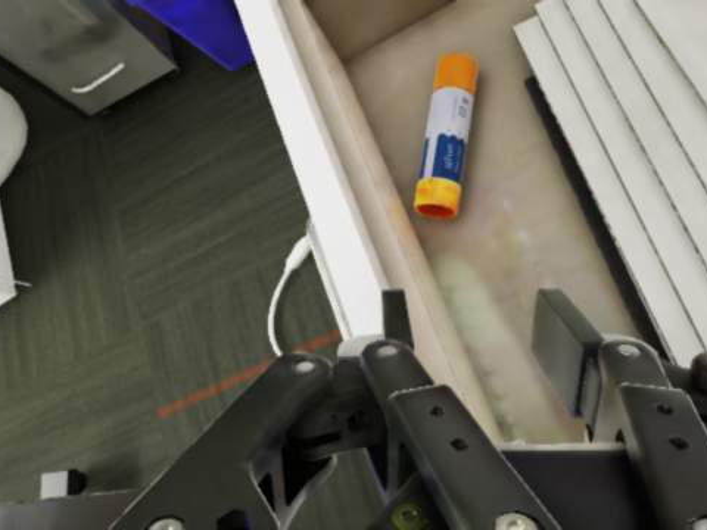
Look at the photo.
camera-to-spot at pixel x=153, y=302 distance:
1.30 m
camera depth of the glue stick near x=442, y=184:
0.32 m
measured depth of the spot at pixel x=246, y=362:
1.17 m
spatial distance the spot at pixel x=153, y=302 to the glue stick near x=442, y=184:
1.12 m
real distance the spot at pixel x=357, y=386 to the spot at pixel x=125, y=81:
1.49 m
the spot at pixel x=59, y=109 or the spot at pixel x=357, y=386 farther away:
the spot at pixel x=59, y=109
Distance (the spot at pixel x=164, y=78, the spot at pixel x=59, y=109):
0.37 m
